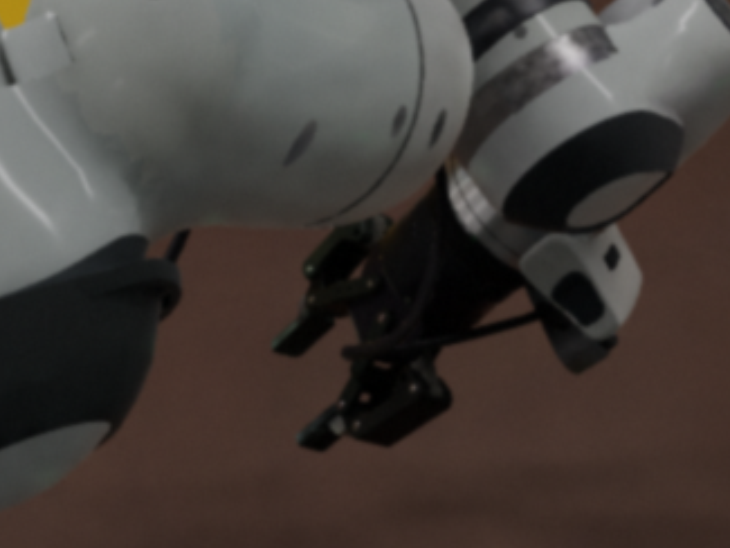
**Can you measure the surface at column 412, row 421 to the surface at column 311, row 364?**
Somewhere around 25.6 cm.

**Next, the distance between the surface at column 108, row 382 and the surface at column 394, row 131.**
Looks like 14.5 cm.

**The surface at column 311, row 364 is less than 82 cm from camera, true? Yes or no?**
no

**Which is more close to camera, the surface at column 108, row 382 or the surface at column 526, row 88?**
the surface at column 108, row 382

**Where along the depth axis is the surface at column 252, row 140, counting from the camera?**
Estimated at 55.2 cm.

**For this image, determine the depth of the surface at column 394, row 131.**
I'd say 61.5 cm.

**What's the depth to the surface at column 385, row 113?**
Maybe 59.9 cm.

